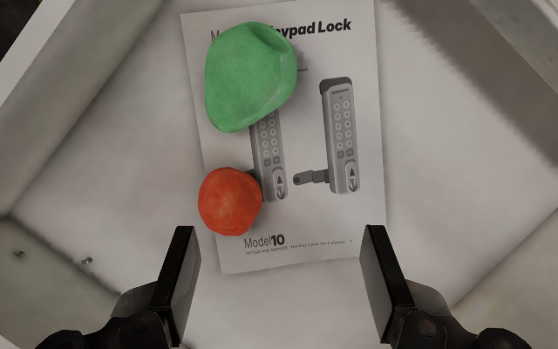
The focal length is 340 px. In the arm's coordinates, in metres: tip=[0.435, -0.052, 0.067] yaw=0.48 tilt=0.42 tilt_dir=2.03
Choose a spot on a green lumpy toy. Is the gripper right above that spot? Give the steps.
Green lumpy toy: pixel (235, 98)
Going straight down, the gripper lands at: (277, 166)
Gap right in the image ≈ -0.028 m
Gap up in the image ≈ 0.056 m
Image right, in the arm's axes = (cos(yaw), sin(yaw)) = (cos(0.48), sin(0.48)) = (0.887, 0.462)
Image up, in the arm's axes = (-sin(yaw), cos(yaw)) = (-0.462, 0.887)
Move = gap right × image right + gap up × image up = -0.028 × (0.887, 0.462) + 0.056 × (-0.462, 0.887) = (-0.051, 0.037) m
Target = tip + move = (0.435, -0.052) + (-0.051, 0.037) = (0.384, -0.015) m
Distance to move = √((-0.051)² + 0.037²) = 0.063 m
Lined up (within 0.02 m)? 0.063 ≥ 0.02, so no
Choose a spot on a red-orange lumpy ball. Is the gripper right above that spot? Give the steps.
Red-orange lumpy ball: pixel (233, 205)
Going straight down, the gripper lands at: (277, 166)
Gap right in the image ≈ -0.033 m
Gap up in the image ≈ -0.020 m
Image right, in the arm's axes = (cos(yaw), sin(yaw)) = (cos(0.48), sin(0.48)) = (0.887, 0.462)
Image up, in the arm's axes = (-sin(yaw), cos(yaw)) = (-0.462, 0.887)
Move = gap right × image right + gap up × image up = -0.033 × (0.887, 0.462) + (-0.020) × (-0.462, 0.887) = (-0.020, -0.033) m
Target = tip + move = (0.435, -0.052) + (-0.020, -0.033) = (0.415, -0.085) m
Distance to move = √((-0.020)² + (-0.033)²) = 0.039 m
Lined up (within 0.02 m)? 0.039 ≥ 0.02, so no
